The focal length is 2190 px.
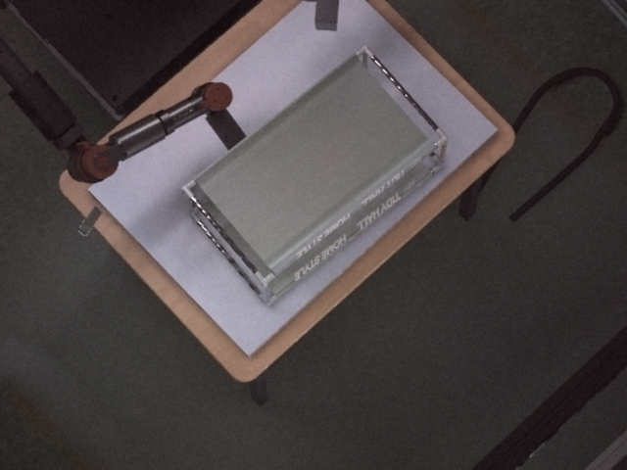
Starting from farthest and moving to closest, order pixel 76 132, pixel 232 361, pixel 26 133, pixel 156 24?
pixel 26 133 → pixel 156 24 → pixel 232 361 → pixel 76 132

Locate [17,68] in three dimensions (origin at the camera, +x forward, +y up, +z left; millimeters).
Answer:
(4195, 321, 569)

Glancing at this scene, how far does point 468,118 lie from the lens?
4640 mm

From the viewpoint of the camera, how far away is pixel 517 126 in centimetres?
522.5

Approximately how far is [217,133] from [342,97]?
0.870 ft

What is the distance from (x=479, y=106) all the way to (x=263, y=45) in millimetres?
481

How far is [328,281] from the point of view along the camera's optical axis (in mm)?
4549

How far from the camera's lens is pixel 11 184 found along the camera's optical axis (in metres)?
5.226

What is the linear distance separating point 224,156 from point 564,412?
1597 mm

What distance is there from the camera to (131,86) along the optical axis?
487.5 centimetres

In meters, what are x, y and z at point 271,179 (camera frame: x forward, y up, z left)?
(4.415, 0.112, 0.084)

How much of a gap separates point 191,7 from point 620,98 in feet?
3.529

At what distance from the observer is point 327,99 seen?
4458 mm

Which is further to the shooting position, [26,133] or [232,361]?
[26,133]

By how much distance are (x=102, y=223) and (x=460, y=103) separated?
80.1 centimetres

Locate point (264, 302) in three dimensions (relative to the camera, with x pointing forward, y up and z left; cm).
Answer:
(452.8, -13.9, 10.2)

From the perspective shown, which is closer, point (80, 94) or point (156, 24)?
point (156, 24)

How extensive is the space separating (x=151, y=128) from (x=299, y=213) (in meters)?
0.342

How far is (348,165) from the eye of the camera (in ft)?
14.501

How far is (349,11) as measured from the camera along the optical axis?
4.710 meters

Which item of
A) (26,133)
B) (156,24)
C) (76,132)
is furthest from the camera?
(26,133)

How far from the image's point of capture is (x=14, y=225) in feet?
17.054

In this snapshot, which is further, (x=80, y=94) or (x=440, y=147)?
(x=80, y=94)
